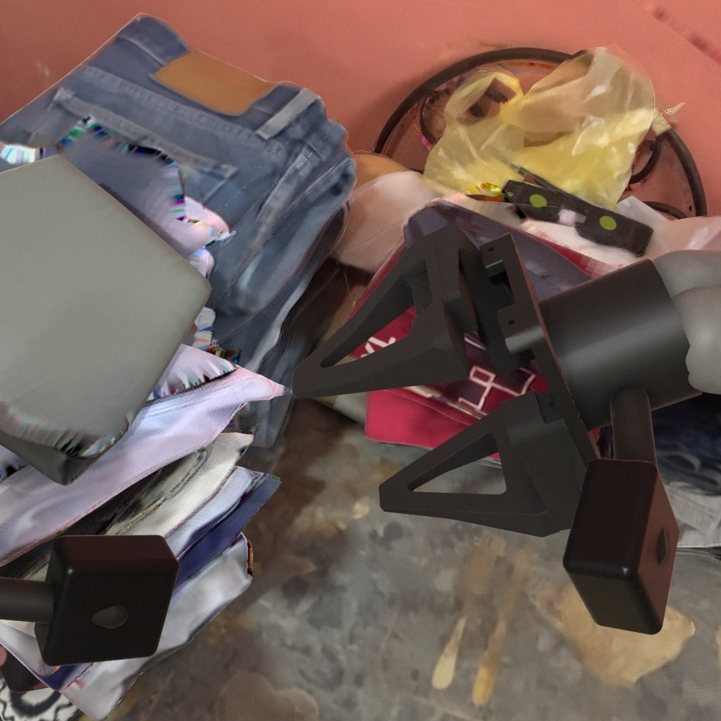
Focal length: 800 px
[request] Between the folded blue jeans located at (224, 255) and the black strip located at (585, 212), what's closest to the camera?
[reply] folded blue jeans
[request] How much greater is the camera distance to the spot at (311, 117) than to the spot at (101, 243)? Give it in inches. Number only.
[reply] 6.8
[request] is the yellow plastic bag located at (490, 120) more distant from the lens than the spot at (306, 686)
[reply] yes
